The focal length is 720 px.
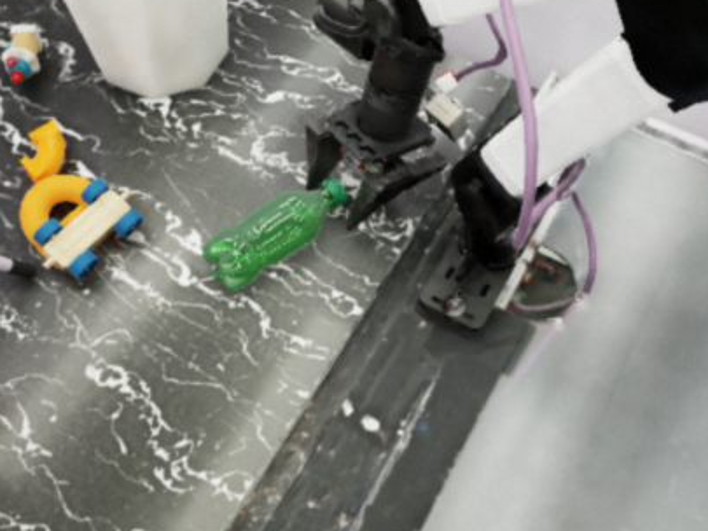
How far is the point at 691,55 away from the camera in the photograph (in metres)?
0.414

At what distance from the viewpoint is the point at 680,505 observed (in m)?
0.661

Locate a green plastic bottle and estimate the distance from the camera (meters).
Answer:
(273, 226), 0.720 meters

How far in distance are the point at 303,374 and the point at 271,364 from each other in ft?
0.109

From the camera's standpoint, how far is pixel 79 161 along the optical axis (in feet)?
2.694

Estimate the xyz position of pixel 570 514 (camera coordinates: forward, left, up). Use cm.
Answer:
(65.2, -19.7, -22.7)

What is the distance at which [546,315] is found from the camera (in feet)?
2.533

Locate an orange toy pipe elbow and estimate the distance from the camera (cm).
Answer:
(48, 149), 79.1 cm

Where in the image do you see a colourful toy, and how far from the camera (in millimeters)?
(84, 224), 735 millimeters

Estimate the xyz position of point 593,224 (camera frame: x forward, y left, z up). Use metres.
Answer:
(0.811, -0.265, 0.045)

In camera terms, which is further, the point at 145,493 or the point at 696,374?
the point at 696,374

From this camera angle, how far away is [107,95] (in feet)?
2.859

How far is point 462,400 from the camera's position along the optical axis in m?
0.701

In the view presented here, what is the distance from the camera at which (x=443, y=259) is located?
0.754 m

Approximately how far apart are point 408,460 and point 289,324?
181 mm

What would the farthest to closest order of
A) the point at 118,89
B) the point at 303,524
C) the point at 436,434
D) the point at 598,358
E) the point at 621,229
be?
the point at 118,89, the point at 621,229, the point at 598,358, the point at 436,434, the point at 303,524

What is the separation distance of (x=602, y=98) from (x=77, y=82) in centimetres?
63.8

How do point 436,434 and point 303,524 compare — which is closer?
point 303,524

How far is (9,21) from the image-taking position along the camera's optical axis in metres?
0.924

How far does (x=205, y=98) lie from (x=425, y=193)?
29.2cm
